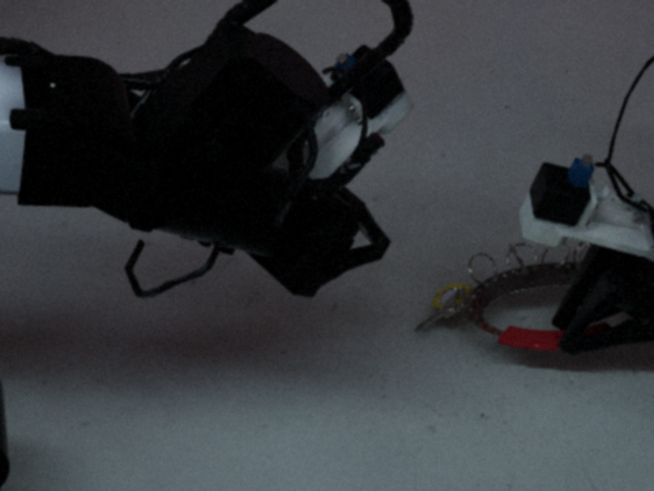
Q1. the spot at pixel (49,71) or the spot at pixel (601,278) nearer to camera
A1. The spot at pixel (49,71), by the look of it.

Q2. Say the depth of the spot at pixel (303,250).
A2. I'd say 0.96 m.

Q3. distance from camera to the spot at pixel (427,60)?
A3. The spot at pixel (427,60) sits about 1.46 m away.

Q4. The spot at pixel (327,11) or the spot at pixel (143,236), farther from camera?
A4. It's the spot at pixel (327,11).

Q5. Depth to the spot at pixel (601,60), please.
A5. I'd say 1.43 m.

